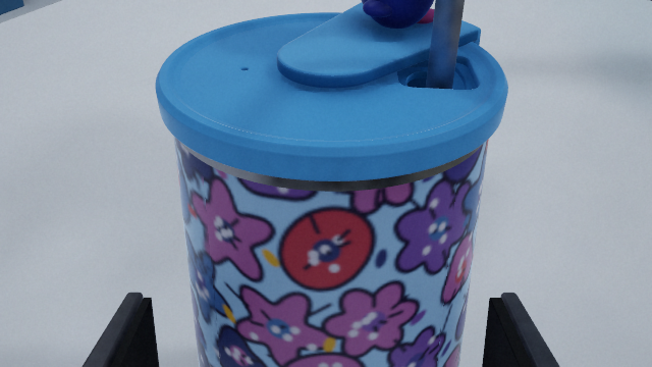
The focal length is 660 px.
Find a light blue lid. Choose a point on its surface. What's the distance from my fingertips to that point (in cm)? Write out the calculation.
Where the fingertips would meet: pixel (321, 340), depth: about 17.9 cm
Light blue lid: pixel (228, 84), depth: about 14.5 cm
Forward = object depth - fingertip depth = 14.5 - 17.9 = -3.4 cm
Right of the fingertips: about -2.0 cm
Down from the fingertips: about -6.4 cm
Total distance = sqrt(forward^2 + right^2 + down^2) = sqrt((-3.4)^2 + (-2.0)^2 + (-6.4)^2) = 7.5 cm
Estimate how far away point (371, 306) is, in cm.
14.2
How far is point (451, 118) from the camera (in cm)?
13.1
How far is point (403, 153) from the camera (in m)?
0.121
